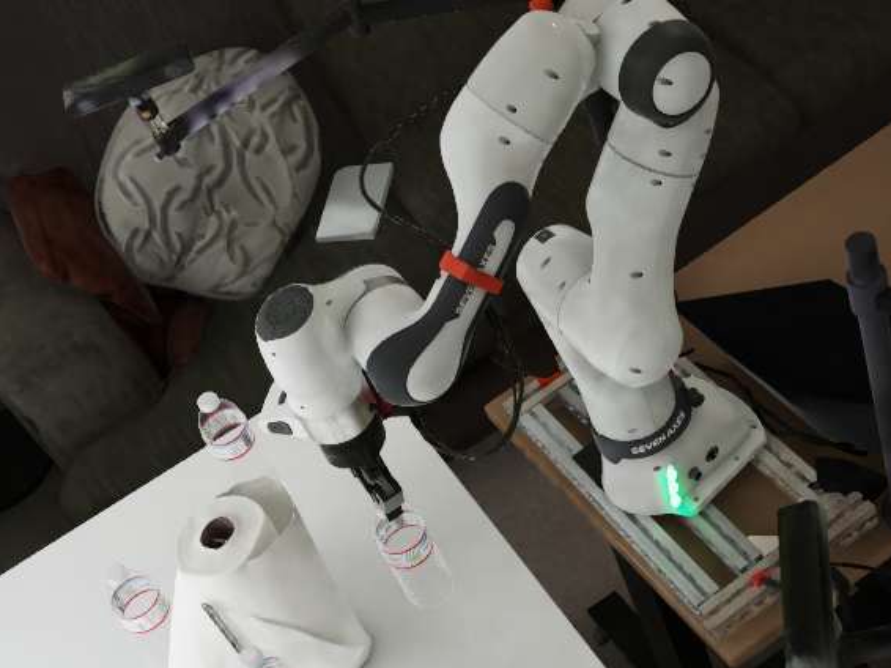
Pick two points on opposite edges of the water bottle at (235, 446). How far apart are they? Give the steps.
Actual size ≈ 6.2 cm
Endpoints: (215, 458), (254, 435)
Size in the image = √((254 − 215)² + (458 − 435)²) = 45 px
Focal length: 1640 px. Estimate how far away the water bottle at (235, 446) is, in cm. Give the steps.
Depth = focal length × actual size / size in the image = 1640 × 6.2 / 45 = 226.0 cm
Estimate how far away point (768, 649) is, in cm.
283.0
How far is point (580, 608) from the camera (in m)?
2.98
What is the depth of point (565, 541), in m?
3.08
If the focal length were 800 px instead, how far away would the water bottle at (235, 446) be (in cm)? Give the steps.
Depth = focal length × actual size / size in the image = 800 × 6.2 / 45 = 110.2 cm
